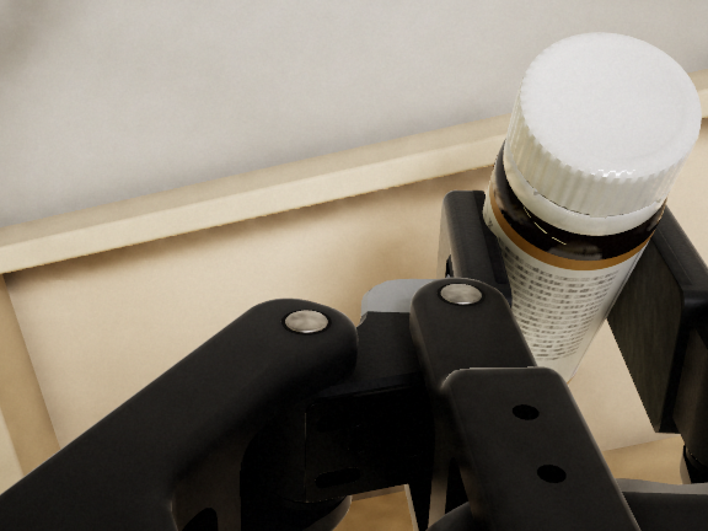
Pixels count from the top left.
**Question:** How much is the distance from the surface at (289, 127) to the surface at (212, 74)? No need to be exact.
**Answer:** The distance from the surface at (289, 127) to the surface at (212, 74) is 0.02m.

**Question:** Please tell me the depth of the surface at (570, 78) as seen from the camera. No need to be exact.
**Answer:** Measured from the camera, the surface at (570, 78) is 0.13m away.

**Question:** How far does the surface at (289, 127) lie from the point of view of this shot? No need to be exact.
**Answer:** The depth of the surface at (289, 127) is 0.23m.

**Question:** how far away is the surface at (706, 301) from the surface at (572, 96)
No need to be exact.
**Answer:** As the crow flies, the surface at (572, 96) to the surface at (706, 301) is 0.03m.

